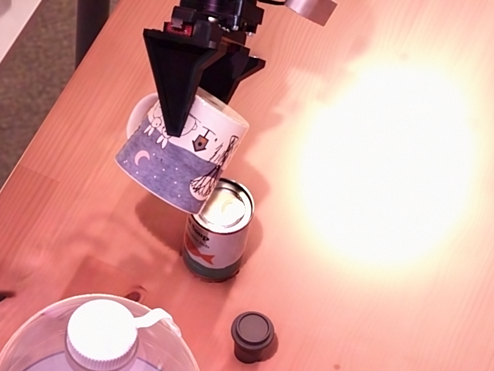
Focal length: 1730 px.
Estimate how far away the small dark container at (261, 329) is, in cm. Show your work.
True span: about 3.5 cm
Edges: (232, 323), (265, 347)
Apparent span = sqrt((265 - 232)^2 + (347 - 323)^2) = 41 px
Depth = focal length * true span / apparent span = 1730 * 3.5 / 41 = 147.7 cm
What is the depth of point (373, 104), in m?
1.623
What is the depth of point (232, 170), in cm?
157.1
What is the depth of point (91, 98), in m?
1.596
